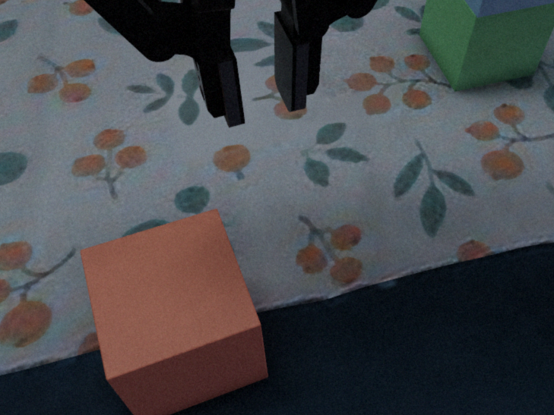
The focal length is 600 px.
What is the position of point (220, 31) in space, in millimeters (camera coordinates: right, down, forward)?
(-19, -61, 208)

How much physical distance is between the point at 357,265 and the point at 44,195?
8.35 inches

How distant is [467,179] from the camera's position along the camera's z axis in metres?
0.406

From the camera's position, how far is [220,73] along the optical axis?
0.736 feet

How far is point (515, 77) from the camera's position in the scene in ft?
1.506

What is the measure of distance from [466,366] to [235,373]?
0.424ft

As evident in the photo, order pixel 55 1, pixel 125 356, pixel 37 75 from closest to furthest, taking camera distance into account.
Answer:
pixel 125 356
pixel 37 75
pixel 55 1

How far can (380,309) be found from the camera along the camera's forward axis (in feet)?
1.162

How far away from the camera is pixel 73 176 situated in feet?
1.373

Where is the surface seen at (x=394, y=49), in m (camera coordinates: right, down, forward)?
(0.096, -0.129, 0.484)

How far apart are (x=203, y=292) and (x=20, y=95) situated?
0.270m

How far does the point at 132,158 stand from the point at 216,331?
0.626 feet

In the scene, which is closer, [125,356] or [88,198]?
[125,356]

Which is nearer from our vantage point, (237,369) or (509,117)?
(237,369)

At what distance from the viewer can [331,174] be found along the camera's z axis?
1.352ft

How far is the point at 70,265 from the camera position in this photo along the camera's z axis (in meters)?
0.378

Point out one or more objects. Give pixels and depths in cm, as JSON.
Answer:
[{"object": "green cube", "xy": [476, 50], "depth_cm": 42.3}, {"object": "orange cube", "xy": [174, 353], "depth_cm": 26.9}]

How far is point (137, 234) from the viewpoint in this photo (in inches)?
12.02
